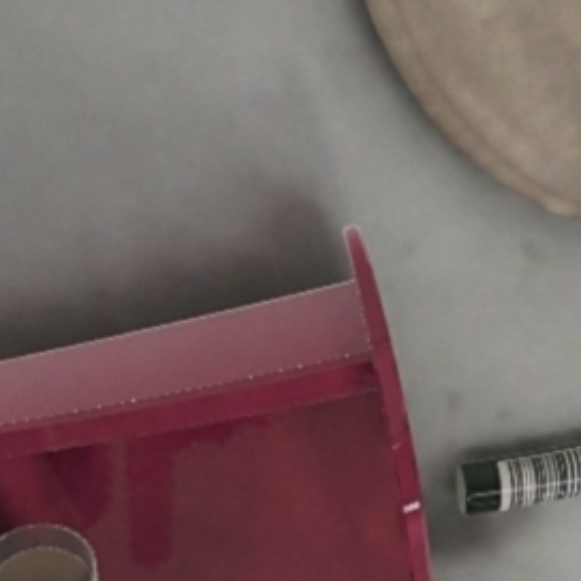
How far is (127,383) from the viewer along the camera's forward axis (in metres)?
0.082

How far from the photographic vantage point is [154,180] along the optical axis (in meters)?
0.103

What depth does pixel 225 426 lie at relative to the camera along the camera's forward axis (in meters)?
0.113

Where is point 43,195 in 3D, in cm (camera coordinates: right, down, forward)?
(-3.9, -1.5, 10.4)

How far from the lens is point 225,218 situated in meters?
0.107

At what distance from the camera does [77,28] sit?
0.091 meters

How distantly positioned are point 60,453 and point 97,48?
71 millimetres

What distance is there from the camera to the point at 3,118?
9.7 centimetres

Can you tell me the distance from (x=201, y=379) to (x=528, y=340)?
69 millimetres

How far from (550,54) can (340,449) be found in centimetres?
7.2

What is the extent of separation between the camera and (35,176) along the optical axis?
4.02 inches

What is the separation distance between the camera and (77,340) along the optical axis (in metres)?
0.117

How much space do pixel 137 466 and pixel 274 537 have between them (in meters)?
0.031

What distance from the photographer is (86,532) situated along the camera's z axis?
127 mm

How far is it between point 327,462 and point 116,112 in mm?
69

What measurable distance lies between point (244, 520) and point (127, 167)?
6.9 cm

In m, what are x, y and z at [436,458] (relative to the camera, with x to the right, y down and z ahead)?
(0.030, 0.033, 0.133)

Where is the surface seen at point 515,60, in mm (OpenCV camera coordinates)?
(31, -30, 86)
